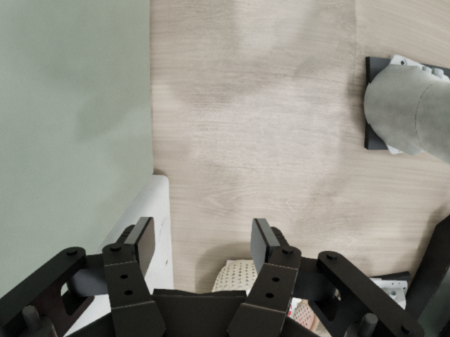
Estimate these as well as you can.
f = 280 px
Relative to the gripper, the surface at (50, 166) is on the left.
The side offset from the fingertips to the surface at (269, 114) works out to 11.1cm to the right.
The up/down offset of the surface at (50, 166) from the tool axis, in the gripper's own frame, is 3.5cm up.
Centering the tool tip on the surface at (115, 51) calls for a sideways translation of 9.5cm to the left.
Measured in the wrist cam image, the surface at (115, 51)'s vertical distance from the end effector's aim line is 13.8cm up.
